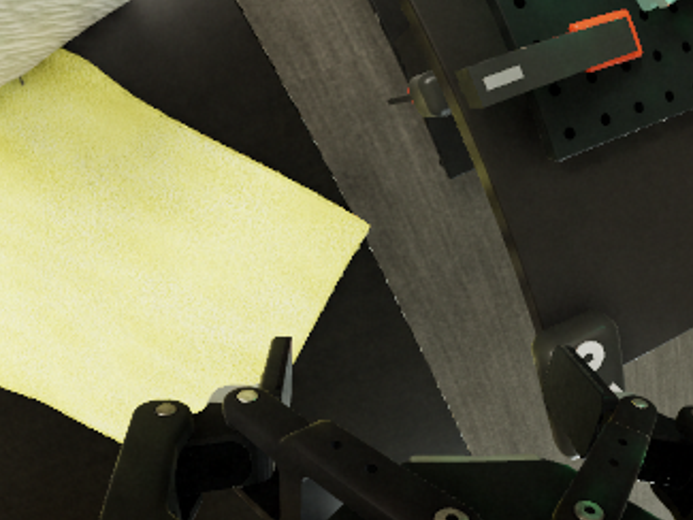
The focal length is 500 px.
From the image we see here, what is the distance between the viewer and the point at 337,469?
0.08 meters

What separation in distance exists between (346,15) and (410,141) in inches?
12.62

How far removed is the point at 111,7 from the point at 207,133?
0.13 m

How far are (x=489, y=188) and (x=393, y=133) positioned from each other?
0.86 m

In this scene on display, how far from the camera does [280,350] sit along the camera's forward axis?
0.465 feet

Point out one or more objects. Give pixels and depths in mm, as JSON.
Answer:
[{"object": "yellow cloth", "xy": [62, 273], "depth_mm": 394}]

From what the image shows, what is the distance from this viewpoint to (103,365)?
0.42 meters

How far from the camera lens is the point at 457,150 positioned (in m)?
1.03

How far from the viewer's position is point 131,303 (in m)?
0.41

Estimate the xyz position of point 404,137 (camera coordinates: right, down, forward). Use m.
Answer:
(0.129, -0.279, 1.107)

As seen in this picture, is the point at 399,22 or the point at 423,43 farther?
the point at 399,22

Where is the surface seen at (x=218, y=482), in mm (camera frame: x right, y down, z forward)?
(-30, 52, 106)

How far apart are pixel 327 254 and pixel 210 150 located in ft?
0.41

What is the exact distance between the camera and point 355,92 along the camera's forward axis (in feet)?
3.52

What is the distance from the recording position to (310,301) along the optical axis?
0.41 metres

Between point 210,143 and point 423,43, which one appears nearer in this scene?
point 423,43

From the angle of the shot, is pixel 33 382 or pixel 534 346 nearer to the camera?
pixel 534 346

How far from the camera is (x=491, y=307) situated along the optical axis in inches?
48.64
